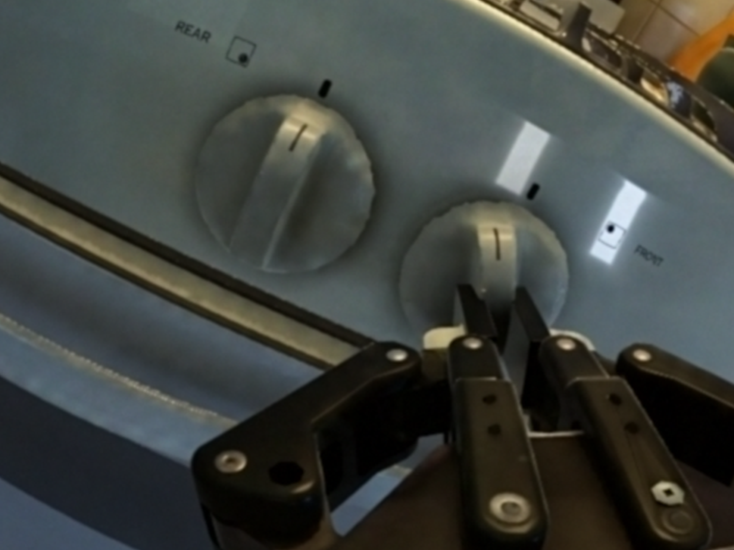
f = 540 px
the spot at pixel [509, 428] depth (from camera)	3 inches.
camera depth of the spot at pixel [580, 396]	4 inches.
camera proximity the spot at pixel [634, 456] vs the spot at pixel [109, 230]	The spot at pixel [634, 456].
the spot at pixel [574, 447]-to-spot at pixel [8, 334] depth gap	3 inches.
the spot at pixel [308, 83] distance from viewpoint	6 inches.
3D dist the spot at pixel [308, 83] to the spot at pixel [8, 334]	6 inches.
